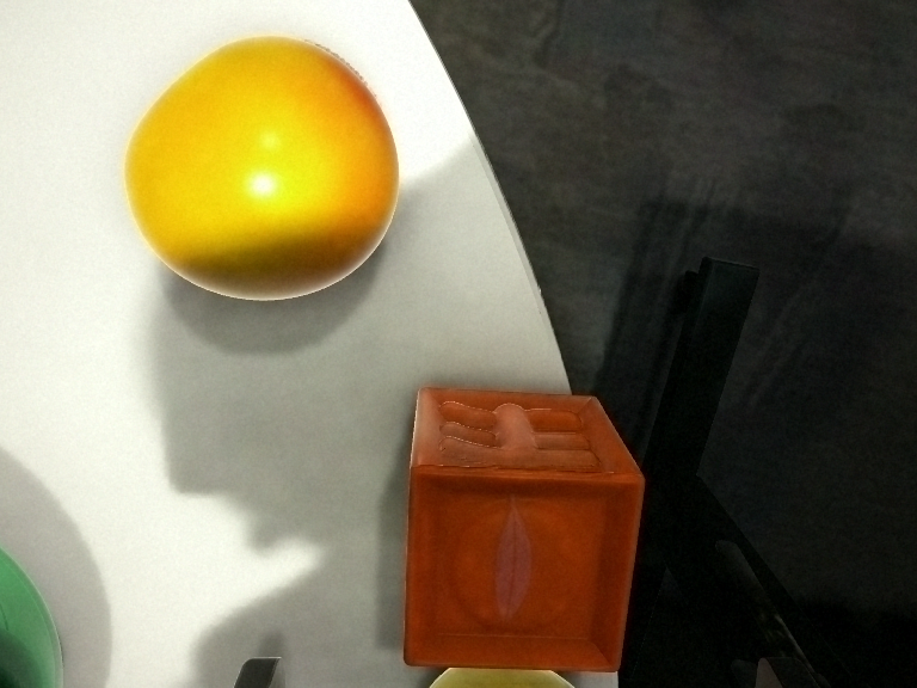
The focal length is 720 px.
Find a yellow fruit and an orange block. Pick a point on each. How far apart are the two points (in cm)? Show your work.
Yellow fruit: at (251, 163), depth ≈ 14.0 cm
Orange block: at (558, 554), depth ≈ 16.9 cm
Gap in the image plane ≈ 10.6 cm
Depth gap = 16.9 - 14.0 = 2.9 cm
Total distance = √(gap in the image plane² + depth gap²) = √(10.6² + 2.9²) = 11.0 cm
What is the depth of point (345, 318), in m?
0.21
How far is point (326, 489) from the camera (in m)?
0.22
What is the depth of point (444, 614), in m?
0.17
